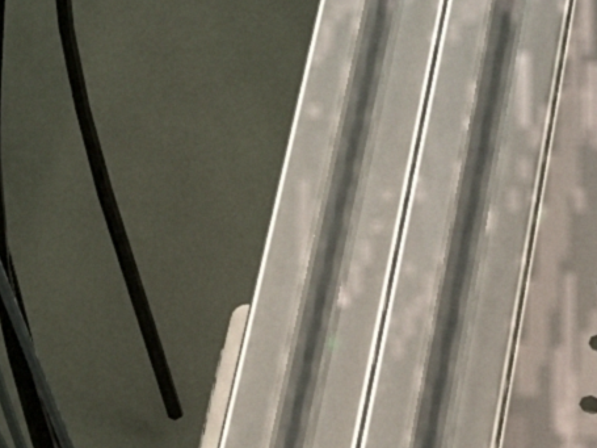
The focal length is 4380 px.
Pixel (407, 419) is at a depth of 1.28 m.
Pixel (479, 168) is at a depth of 1.38 m.
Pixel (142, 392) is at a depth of 2.28 m.
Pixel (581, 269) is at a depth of 1.33 m.
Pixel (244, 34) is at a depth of 2.47 m.
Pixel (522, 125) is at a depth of 1.37 m.
